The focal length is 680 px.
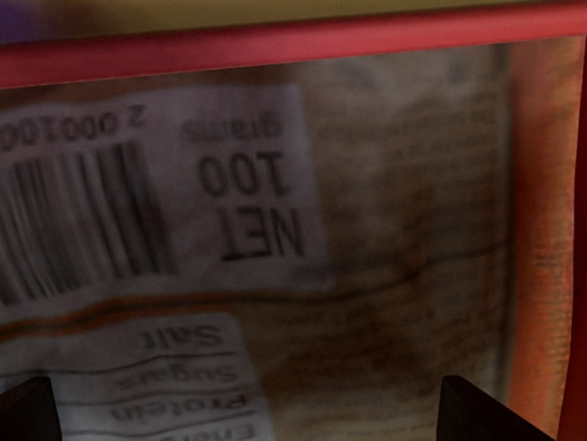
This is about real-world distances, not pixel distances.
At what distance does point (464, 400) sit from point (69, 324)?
0.195 feet

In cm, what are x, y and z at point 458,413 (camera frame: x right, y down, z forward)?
(2.4, 2.8, 9.9)

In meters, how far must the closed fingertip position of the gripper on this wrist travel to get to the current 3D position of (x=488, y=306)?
0.045

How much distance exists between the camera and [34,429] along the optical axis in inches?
3.98

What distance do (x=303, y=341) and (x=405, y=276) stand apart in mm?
20

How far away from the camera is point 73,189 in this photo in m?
0.096

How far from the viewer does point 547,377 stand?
0.134 meters

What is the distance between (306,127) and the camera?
102 mm

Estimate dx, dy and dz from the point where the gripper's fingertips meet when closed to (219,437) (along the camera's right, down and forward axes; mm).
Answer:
(-6, 7, 4)

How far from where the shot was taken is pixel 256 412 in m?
0.117

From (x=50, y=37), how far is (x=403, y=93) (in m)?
0.075

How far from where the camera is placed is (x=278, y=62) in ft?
0.118

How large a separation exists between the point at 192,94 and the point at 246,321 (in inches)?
1.41

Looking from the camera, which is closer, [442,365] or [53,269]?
[53,269]

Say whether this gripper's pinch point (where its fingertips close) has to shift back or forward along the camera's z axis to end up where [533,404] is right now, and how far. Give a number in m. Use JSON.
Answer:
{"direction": "forward", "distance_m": 0.023}

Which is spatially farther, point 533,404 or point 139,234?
point 533,404

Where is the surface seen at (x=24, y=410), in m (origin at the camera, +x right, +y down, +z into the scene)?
(-0.038, 0.027, 0.097)

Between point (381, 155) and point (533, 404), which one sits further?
point (533, 404)

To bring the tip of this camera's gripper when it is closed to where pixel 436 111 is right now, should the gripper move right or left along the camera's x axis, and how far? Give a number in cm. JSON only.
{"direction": "right", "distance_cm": 2.9}

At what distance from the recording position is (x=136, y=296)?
4.10 inches

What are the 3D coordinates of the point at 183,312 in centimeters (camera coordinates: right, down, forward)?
(-1.7, 1.4, 10.6)

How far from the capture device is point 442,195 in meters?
0.110

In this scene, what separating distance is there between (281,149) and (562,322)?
0.216 feet

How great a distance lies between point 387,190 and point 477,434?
1.50 inches

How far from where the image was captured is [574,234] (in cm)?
12.4
